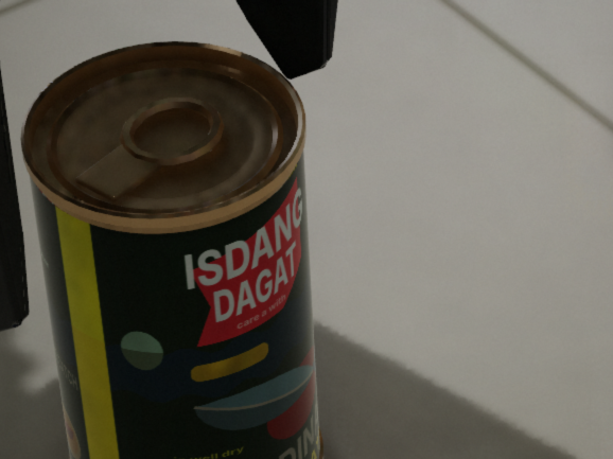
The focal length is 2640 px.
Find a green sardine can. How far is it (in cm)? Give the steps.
Pixel: (215, 138)
Opposite edges: (44, 285), (310, 270)
Size in pixels = √((310 − 44)² + (285 − 270)²) = 266 px
Actual size ≈ 5.0 cm
Distance = focal length × actual size / size in pixels = 2640 × 5.0 / 266 = 49.6 cm
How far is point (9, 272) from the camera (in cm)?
44.7
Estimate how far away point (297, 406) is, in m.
0.517
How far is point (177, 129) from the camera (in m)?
0.493
